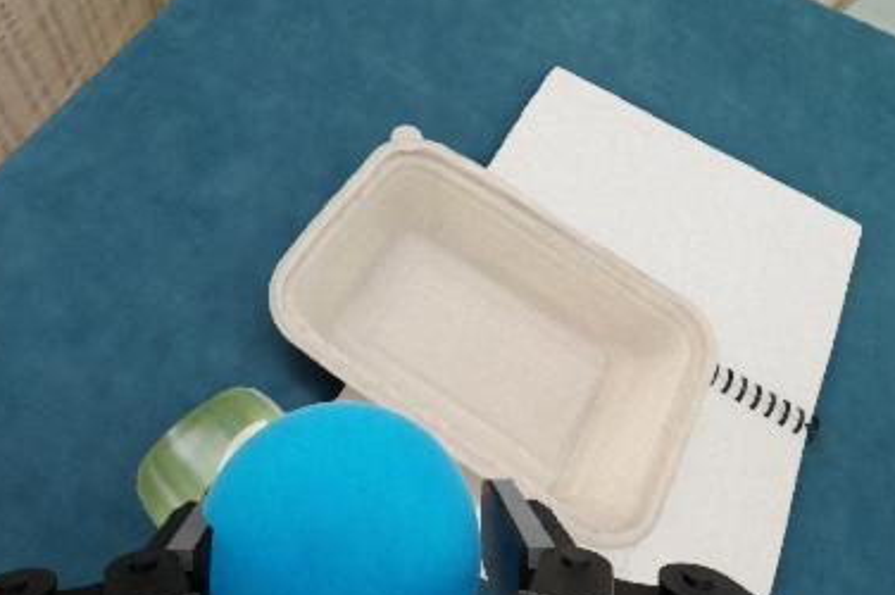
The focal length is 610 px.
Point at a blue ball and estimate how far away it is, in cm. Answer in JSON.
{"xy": [293, 536], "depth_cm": 10.9}
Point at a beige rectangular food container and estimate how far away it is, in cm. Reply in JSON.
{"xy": [384, 303], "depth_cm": 30.9}
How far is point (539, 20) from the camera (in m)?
0.42
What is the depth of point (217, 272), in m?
0.31
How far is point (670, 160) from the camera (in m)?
0.37
